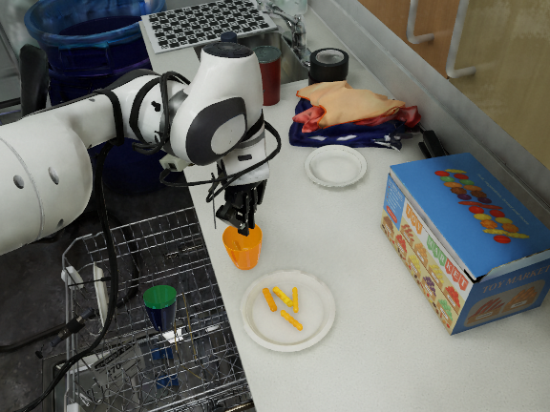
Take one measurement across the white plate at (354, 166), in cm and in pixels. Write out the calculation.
True size: about 15.3 cm
Edges: (303, 165), (367, 165)
Size in the image = 367 - 303 = 64 px
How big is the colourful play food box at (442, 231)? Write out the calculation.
True size: about 34.3 cm
Edges: (385, 192), (542, 301)
Size in the image = sqrt((542 - 385)^2 + (301 - 192)^2) = 191 px
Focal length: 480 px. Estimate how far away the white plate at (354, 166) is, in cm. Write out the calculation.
Distance = focal length * true size / size in the image = 480 * 15.3 / 64 = 114.8 cm
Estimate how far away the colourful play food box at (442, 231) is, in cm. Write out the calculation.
Distance = focal length * true size / size in the image = 480 * 34.3 / 191 = 86.2 cm
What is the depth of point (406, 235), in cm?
92.6
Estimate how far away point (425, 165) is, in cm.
92.2
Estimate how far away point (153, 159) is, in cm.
227.9
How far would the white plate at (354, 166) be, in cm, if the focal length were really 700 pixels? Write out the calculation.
Distance = focal length * true size / size in the image = 700 * 15.3 / 64 = 167.3 cm
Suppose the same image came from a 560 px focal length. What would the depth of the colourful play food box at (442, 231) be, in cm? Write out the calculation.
Distance = focal length * true size / size in the image = 560 * 34.3 / 191 = 100.6 cm
